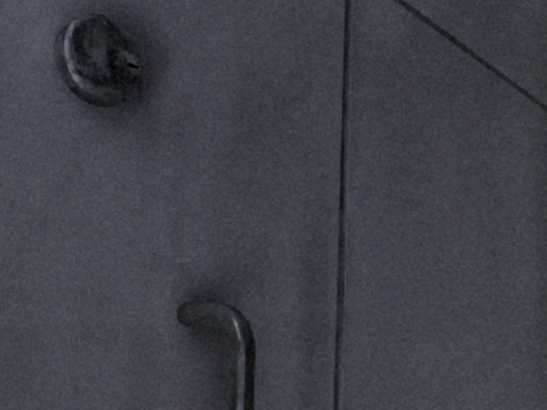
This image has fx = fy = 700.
### Which is at less depth: the point at (194, 250) or the point at (378, 133)?
Going with the point at (194, 250).

### Give the 3D distance separating the point at (65, 288) and the point at (378, 133). (Unit: cm)
~16.3 cm

### Can you see whether the point at (341, 301) or the point at (44, 340) is farther from the camera?
Probably the point at (341, 301).

### Where along the depth axis is the point at (413, 229), counting from the camera (cm)?
I'd say 33.2 cm.

### What's the range from the camera to the point at (65, 288) (cm)?
The point at (65, 288) sits about 20.4 cm away.

### Depth to the point at (290, 329), please. (Unit: cm)
I'd estimate 26.6 cm.

### How far is the point at (413, 229) away from the point at (194, 250) (cm)?
Approximately 13.2 cm.

### How far is it from the point at (44, 340) over to the point at (290, 329) (cm)?
It comes to 9.6 cm.

